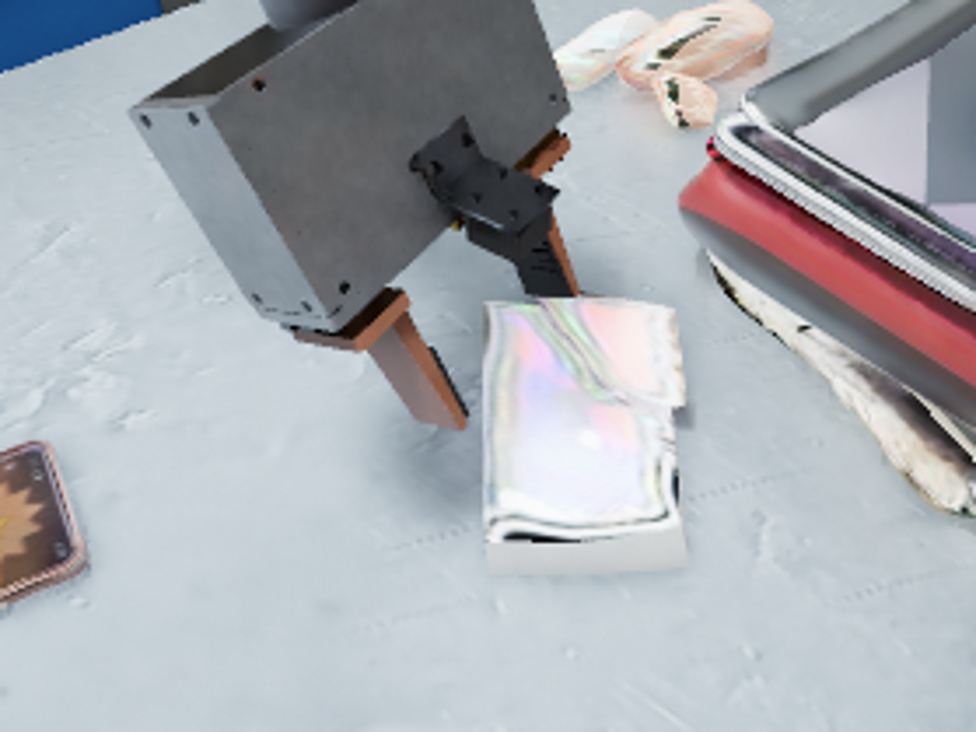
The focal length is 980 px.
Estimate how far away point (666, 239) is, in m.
0.63
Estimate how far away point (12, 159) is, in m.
0.64
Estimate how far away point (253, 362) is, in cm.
53.6
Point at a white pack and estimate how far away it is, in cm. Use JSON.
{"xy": [554, 425], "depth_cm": 48.6}
